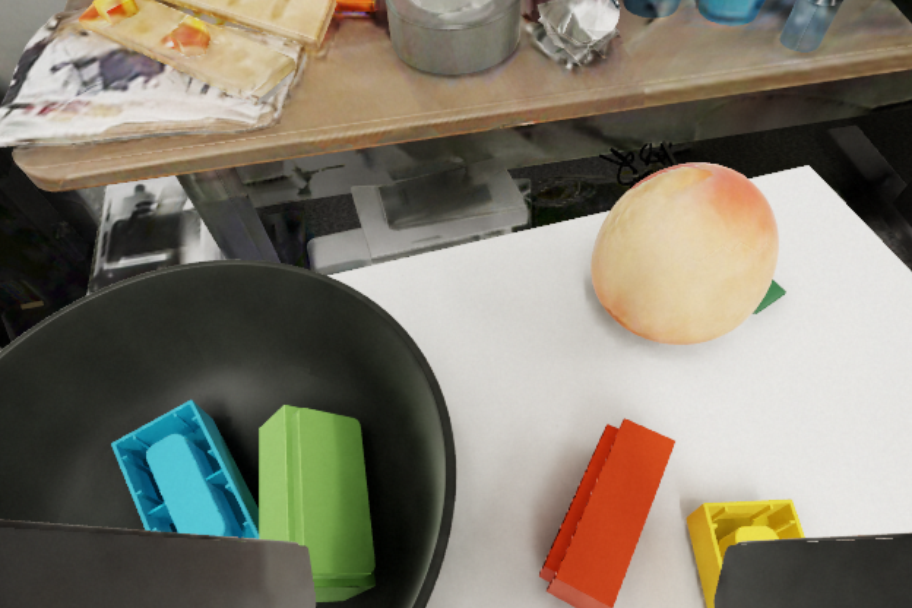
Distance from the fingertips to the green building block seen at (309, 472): 12.1 centimetres.
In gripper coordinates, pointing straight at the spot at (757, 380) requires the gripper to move down.
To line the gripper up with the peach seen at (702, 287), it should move 8.0 centimetres to the right and 0.5 centimetres up.
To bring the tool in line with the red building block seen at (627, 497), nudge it right.
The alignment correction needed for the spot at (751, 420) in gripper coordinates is 11.5 centimetres to the right and 5.5 centimetres down.
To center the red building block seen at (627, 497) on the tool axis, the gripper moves 4.8 centimetres to the right and 5.7 centimetres down.
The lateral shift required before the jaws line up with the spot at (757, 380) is 12.2 centimetres to the right.
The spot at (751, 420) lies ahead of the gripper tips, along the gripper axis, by 14.7 centimetres.
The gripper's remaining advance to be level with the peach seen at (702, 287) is 13.8 centimetres.
